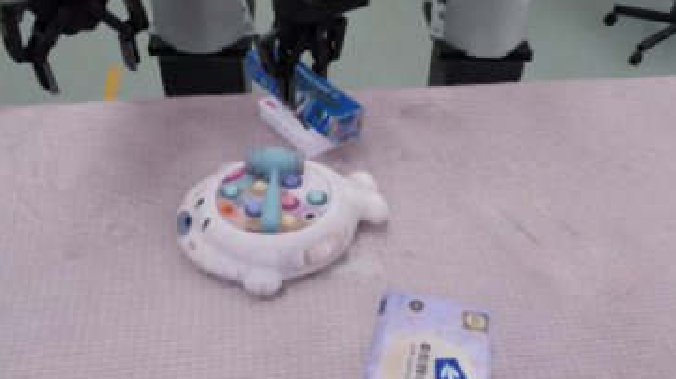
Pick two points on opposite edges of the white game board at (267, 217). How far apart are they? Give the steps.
Physical size ≈ 23.8 cm
Endpoints: (190, 258), (357, 171)
Size in the image = √((357 − 190)² + (258 − 171)²) = 188 px
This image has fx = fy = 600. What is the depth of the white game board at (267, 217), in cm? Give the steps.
Depth = focal length × physical size / size in the image = 600 × 23.8 / 188 = 76.0 cm
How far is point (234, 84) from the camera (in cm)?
106.1
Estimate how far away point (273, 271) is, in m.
0.676
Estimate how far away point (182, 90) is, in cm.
106.0
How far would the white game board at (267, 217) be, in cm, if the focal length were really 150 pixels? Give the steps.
Depth = focal length × physical size / size in the image = 150 × 23.8 / 188 = 19.0 cm
